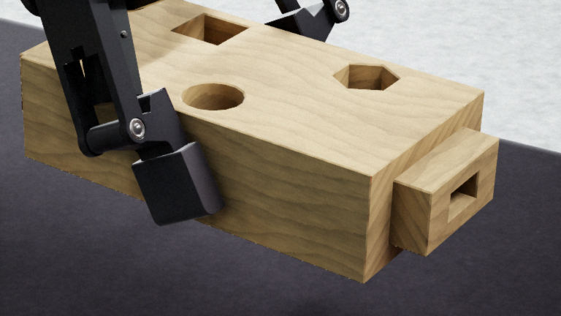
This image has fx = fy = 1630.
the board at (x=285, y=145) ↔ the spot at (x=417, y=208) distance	4 cm.
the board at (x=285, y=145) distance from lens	39 cm.
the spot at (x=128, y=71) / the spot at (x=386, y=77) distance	8 cm.
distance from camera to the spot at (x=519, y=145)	57 cm.
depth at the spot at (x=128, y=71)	39 cm.
